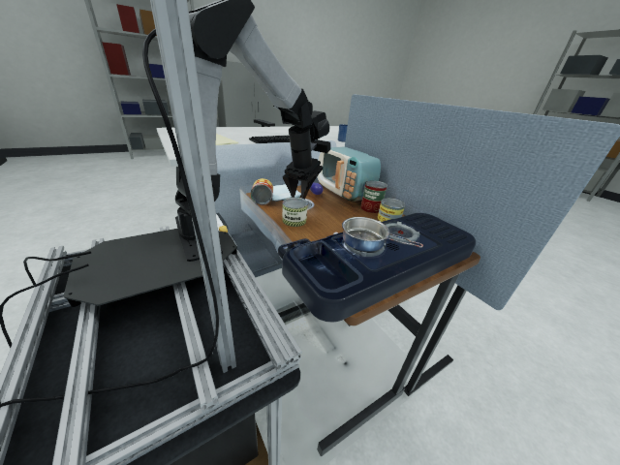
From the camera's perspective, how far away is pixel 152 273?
445mm

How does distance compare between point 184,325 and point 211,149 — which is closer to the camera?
point 184,325

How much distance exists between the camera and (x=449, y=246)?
1.820 ft

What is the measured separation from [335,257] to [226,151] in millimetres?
632

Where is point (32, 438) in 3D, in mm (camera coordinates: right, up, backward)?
(-320, -237, -286)

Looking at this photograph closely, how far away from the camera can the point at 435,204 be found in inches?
27.45

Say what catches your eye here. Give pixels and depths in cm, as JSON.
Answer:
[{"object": "dark blue toy stove", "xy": [352, 287], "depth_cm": 41.8}, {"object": "pineapple can", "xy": [391, 214], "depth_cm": 69.8}, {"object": "silver metal pan", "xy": [355, 227], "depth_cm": 56.4}, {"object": "tomato soup can", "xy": [370, 195], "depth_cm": 75.0}]

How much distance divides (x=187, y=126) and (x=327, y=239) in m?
0.382

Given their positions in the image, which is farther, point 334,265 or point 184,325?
point 334,265

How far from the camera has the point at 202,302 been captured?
0.474m

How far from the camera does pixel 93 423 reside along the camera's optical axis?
30.2cm

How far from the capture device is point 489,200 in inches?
22.83

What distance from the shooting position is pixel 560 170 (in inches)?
18.46

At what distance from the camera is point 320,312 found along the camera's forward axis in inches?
15.72

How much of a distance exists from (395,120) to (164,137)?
1207 mm

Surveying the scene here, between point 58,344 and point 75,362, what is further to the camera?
point 58,344

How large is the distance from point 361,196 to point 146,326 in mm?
653

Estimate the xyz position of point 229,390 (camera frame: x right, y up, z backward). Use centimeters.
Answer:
(-10.8, -21.2, -33.2)
